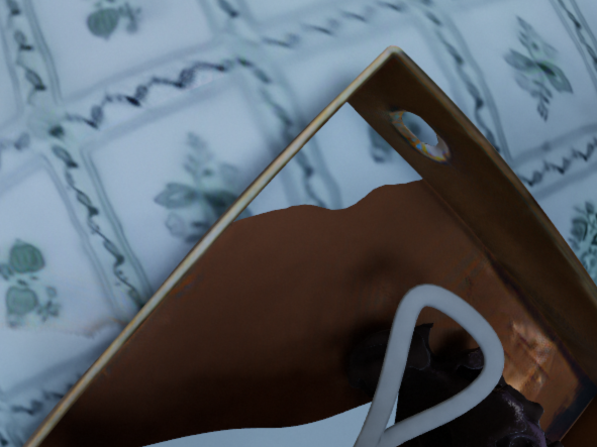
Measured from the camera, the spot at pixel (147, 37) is 20.4 centimeters away.
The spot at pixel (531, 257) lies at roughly 18.9 centimeters from the camera.
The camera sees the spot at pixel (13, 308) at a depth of 19.7 centimeters.
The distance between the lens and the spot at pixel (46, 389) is 20.0 centimeters.
